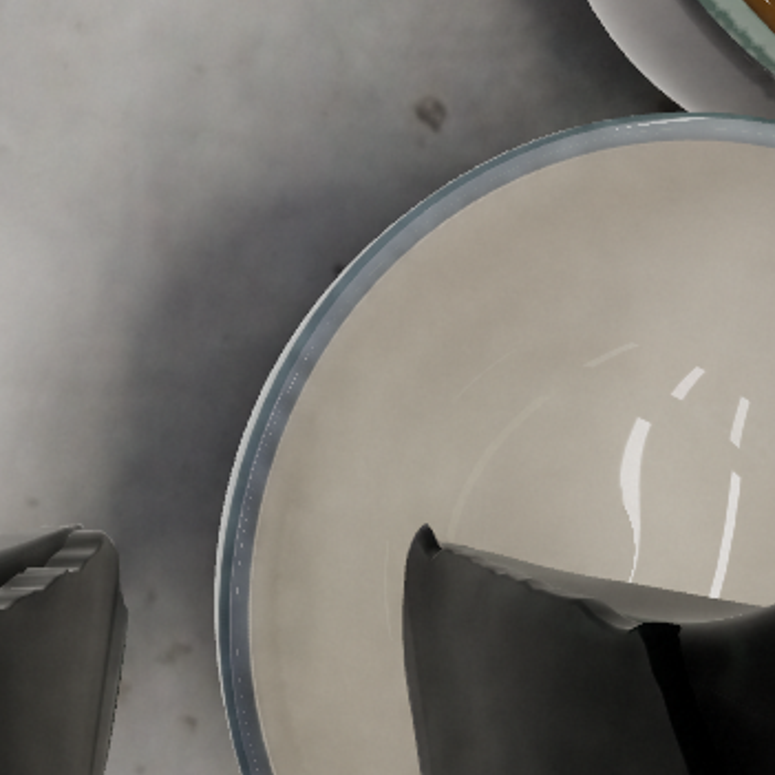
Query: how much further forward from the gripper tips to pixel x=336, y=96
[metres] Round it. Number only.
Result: 0.10
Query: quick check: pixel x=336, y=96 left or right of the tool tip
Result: right
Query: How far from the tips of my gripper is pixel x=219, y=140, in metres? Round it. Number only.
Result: 0.09
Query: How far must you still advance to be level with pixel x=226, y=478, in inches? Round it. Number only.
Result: 2
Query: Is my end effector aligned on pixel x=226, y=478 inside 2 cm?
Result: No.
